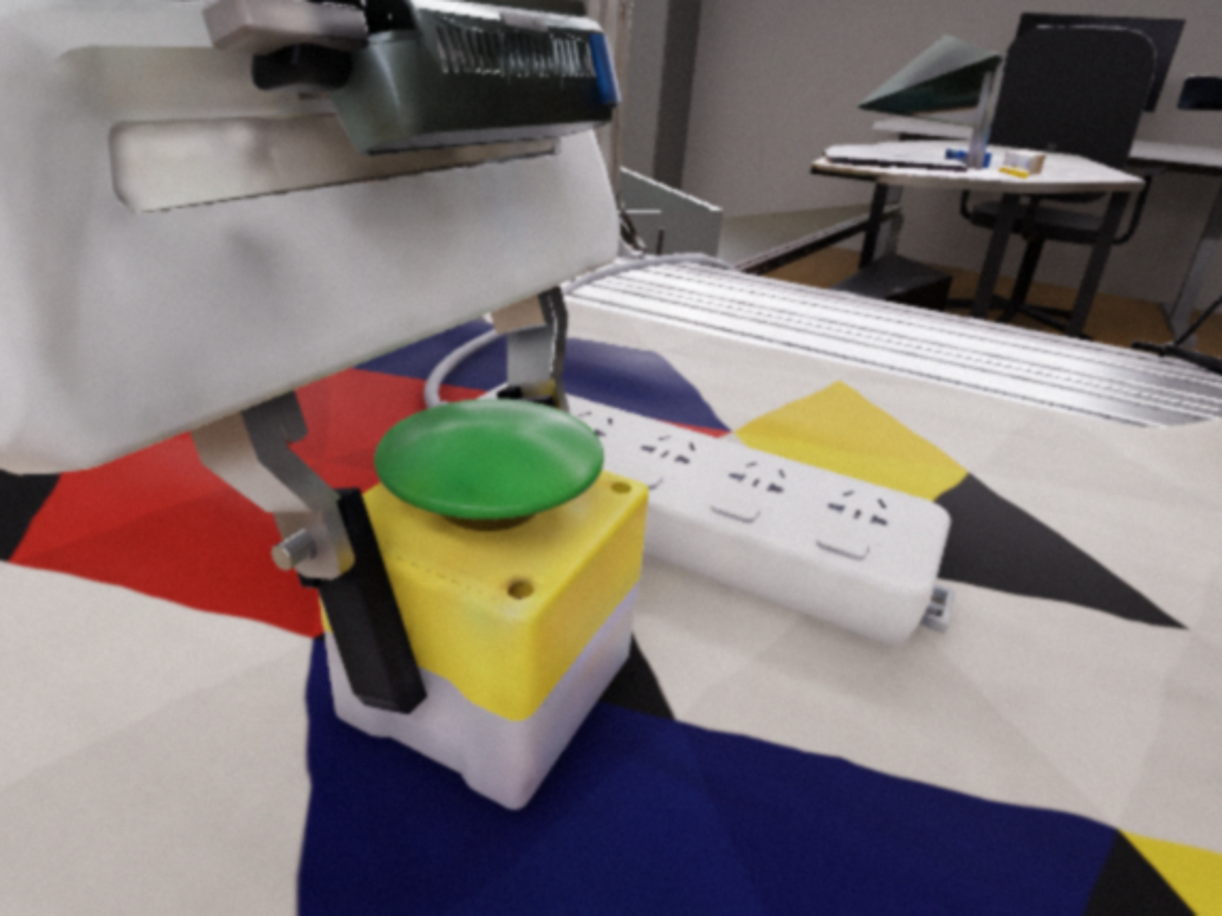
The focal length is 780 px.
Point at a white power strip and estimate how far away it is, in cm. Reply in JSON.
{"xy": [787, 526], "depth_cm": 29.7}
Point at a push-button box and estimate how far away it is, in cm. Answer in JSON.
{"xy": [472, 577], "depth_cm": 18.8}
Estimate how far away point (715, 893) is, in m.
0.190
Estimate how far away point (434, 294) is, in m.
0.196
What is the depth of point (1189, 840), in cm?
21.7
